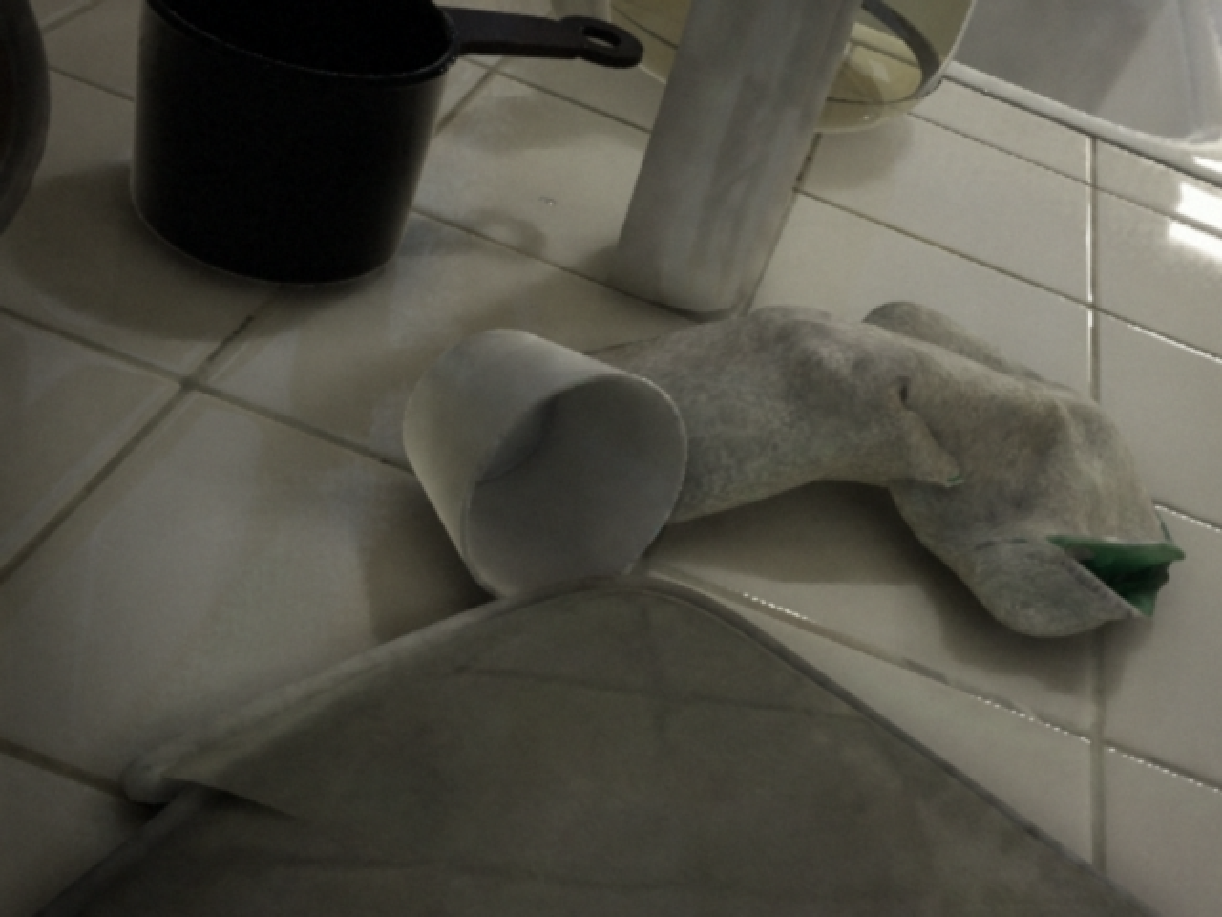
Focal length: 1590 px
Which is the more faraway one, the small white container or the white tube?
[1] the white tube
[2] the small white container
1
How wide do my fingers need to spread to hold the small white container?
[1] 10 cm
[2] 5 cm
2
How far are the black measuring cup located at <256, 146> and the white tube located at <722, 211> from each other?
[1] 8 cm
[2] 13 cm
2
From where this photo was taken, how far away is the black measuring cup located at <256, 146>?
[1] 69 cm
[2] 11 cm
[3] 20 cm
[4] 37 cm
4
